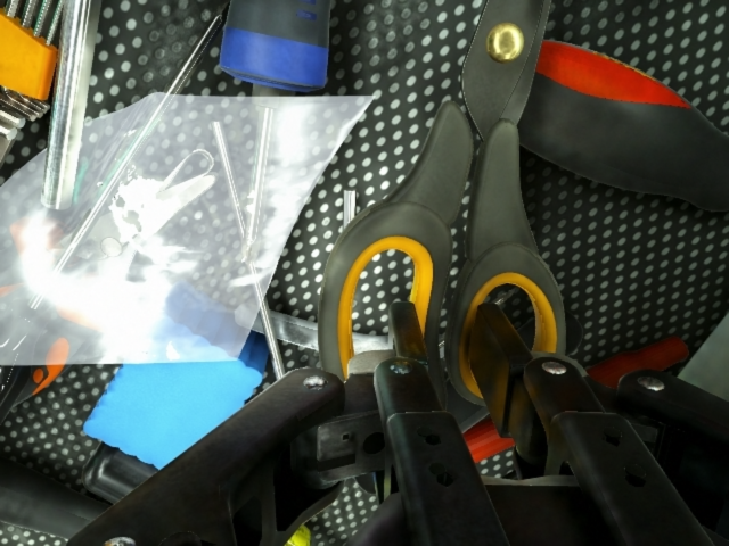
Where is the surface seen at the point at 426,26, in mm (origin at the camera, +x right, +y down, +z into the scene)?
(21, -85, 182)

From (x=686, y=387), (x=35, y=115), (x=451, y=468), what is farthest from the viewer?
(x=35, y=115)

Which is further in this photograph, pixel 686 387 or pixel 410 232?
pixel 410 232

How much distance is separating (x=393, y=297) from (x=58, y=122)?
133 millimetres

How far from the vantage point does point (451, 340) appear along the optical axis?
158 millimetres

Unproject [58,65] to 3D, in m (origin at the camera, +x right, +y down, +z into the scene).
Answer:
(-0.092, -0.062, 0.160)

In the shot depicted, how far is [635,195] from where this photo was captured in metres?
0.207

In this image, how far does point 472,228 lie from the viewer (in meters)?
0.147

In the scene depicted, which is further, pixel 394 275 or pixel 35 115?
pixel 394 275

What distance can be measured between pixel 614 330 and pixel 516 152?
0.126m

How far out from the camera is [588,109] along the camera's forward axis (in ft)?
0.536

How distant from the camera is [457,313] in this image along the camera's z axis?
155 millimetres

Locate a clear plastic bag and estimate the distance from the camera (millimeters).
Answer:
[146, 211], 173 millimeters

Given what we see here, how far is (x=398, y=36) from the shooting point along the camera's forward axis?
18.3 cm

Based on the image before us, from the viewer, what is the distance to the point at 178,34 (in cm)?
18.0

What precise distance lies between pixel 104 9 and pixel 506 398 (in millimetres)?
175

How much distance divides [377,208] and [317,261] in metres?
0.073

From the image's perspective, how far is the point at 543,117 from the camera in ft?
0.544
